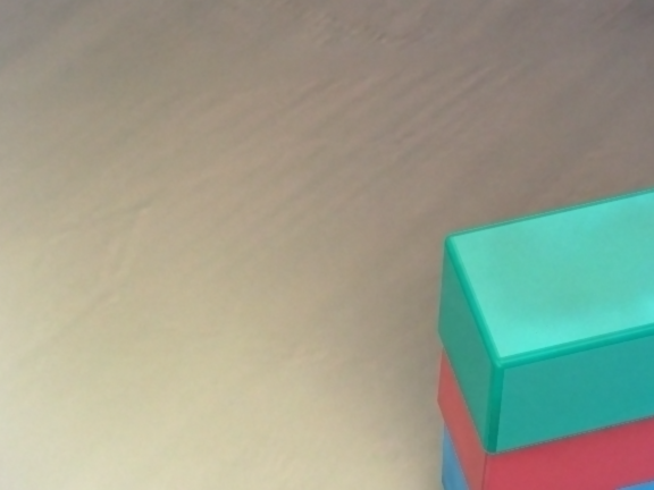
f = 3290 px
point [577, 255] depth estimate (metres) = 0.564
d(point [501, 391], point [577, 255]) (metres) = 0.028
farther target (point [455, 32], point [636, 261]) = point [455, 32]
